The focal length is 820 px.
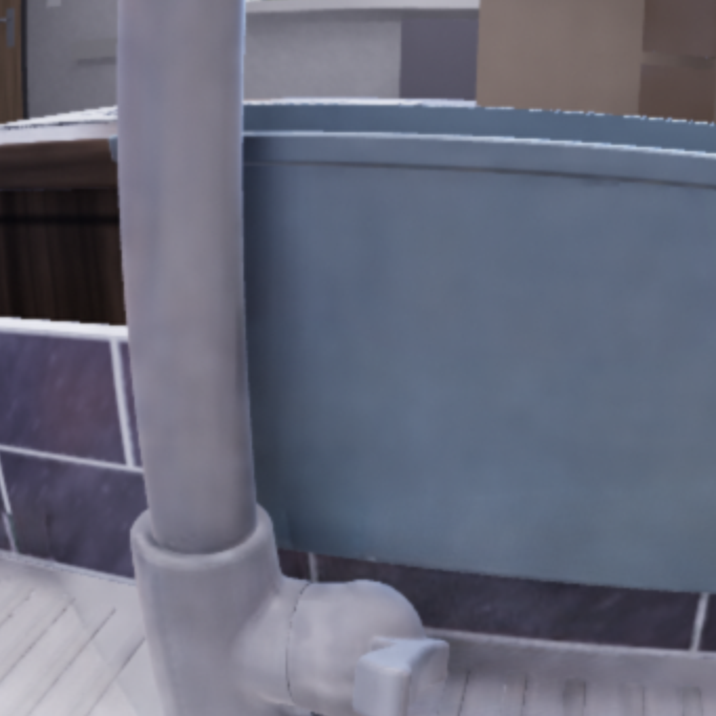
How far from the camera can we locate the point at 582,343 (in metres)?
0.176

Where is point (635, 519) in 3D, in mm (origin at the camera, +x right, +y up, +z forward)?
(68, -41, 192)

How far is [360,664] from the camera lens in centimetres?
13.4

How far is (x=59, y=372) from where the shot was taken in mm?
267

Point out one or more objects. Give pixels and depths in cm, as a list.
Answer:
- tap lever (339,675): 17.3 cm

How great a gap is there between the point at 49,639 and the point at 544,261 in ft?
0.681

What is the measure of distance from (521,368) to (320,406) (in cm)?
5.2

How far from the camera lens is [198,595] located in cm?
17.6

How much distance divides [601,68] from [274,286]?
0.367 m

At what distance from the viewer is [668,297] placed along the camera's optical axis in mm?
166

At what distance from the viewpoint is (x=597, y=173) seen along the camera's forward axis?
157 millimetres

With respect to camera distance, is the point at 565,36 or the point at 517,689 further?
the point at 565,36

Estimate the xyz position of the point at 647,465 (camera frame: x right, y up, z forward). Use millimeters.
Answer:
(69, -26, 185)

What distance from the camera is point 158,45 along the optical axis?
141mm

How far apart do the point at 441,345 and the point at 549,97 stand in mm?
361

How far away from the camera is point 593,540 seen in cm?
19.8

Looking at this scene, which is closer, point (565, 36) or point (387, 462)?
point (387, 462)
